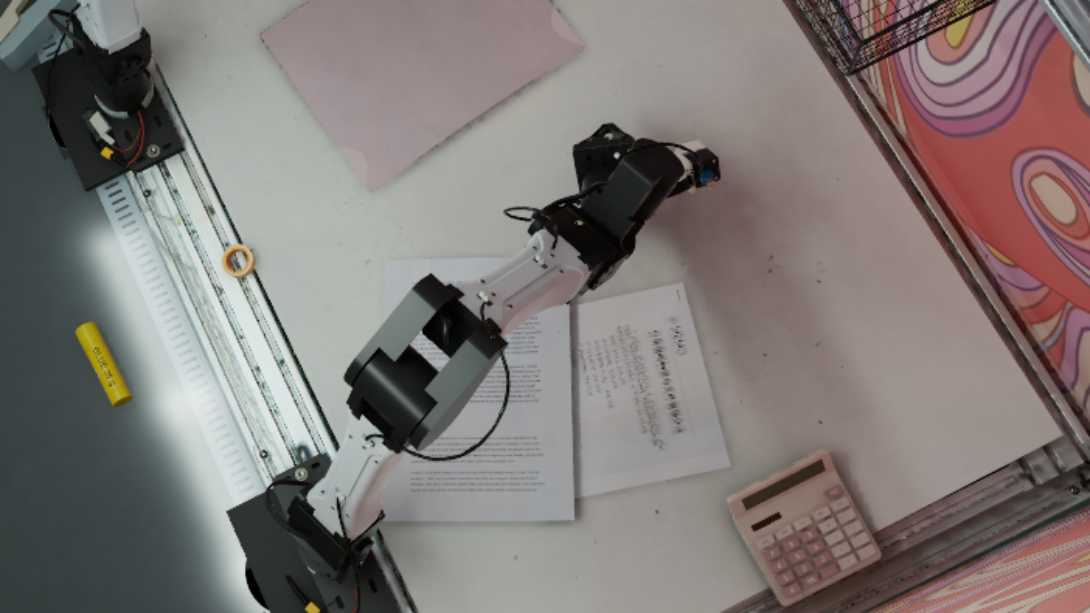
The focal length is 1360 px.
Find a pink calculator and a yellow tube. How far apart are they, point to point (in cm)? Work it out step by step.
Pink calculator: pixel (814, 550), depth ≈ 140.9 cm
Yellow tube: pixel (98, 360), depth ≈ 155.1 cm
Gap in the image plane ≈ 79.5 cm
Depth gap = 155.1 - 140.9 = 14.2 cm
Distance = sqrt(gap in the image plane^2 + depth gap^2) = sqrt(79.5^2 + 14.2^2) = 80.8 cm
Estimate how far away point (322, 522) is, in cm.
133.7
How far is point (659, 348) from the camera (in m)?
1.498
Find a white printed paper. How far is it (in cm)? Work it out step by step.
Pixel: (656, 419)
Edge pixels: (614, 296), (653, 482)
Apparent span = sqrt((653 - 614)^2 + (482 - 296)^2) = 190 px
True span ≈ 21.0 cm
Distance = focal length * true span / apparent span = 1360 * 21.0 / 190 = 150.3 cm
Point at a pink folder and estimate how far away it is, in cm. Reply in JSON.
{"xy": [463, 25], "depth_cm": 161.8}
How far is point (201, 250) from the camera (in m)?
1.611
